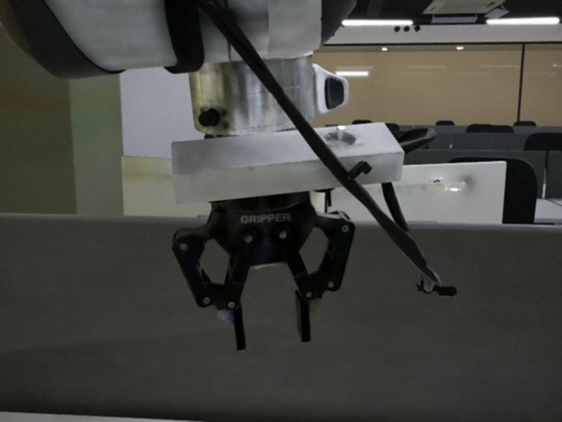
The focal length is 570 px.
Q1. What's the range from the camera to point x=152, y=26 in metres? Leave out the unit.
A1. 0.261

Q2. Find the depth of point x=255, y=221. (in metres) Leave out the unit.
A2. 0.422

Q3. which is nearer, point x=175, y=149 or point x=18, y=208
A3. point x=175, y=149

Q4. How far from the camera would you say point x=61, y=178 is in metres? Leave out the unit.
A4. 1.961

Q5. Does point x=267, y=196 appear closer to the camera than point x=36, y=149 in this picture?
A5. Yes

